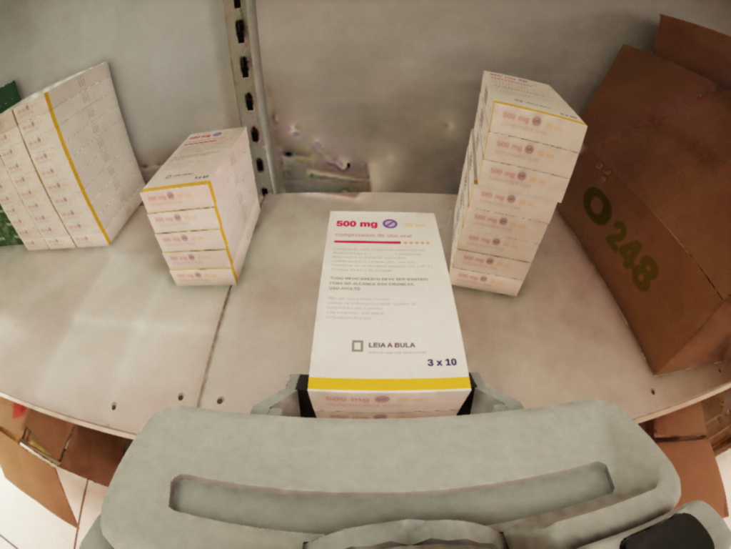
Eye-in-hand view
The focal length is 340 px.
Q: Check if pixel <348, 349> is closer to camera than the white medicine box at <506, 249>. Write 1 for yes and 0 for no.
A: 1
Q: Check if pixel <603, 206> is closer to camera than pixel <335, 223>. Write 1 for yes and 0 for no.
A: 0
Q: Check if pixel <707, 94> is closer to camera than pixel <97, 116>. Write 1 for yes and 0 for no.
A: 1
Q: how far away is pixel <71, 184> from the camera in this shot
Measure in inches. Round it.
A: approx. 12 in
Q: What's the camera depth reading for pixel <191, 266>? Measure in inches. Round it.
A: approx. 12 in
